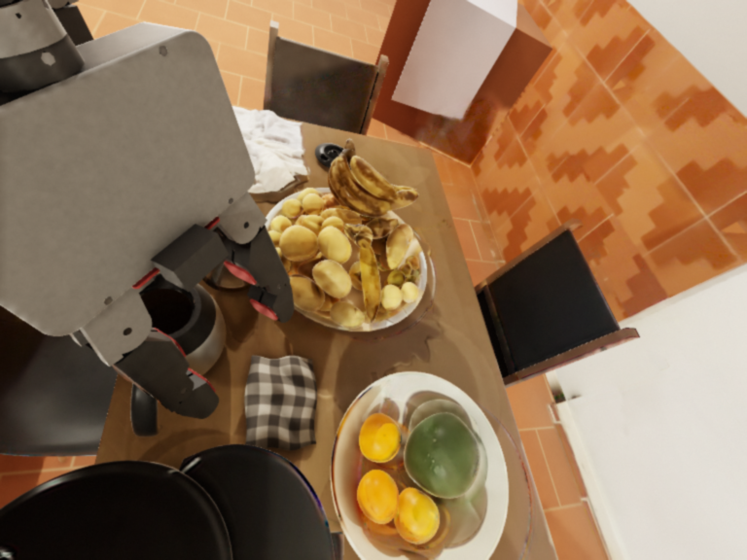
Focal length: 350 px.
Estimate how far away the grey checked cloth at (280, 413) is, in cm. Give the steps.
Physical size ≈ 12.7 cm
Edges: (280, 357), (280, 448)
Apparent size = 448 - 357 = 91 px
Distance from the camera = focal length × physical size / apparent size = 350 × 12.7 / 91 = 48.8 cm
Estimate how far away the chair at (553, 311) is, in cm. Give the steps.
Physical size ≈ 31.6 cm
Edges: (529, 247), (572, 362)
Apparent size = √((572 - 529)² + (362 - 247)²) = 123 px
Distance from the camera = focal length × physical size / apparent size = 350 × 31.6 / 123 = 89.9 cm
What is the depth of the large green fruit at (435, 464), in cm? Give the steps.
Physical size ≈ 10.3 cm
Edges: (416, 484), (469, 430)
Apparent size = √((469 - 416)² + (484 - 430)²) = 76 px
Distance from the camera = focal length × physical size / apparent size = 350 × 10.3 / 76 = 47.4 cm
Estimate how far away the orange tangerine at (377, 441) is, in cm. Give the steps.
Physical size ≈ 6.1 cm
Edges: (369, 459), (390, 418)
Apparent size = √((390 - 369)² + (459 - 418)²) = 46 px
Distance from the camera = focal length × physical size / apparent size = 350 × 6.1 / 46 = 46.4 cm
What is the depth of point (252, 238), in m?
0.321
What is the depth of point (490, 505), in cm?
47.9
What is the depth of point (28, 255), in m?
0.178
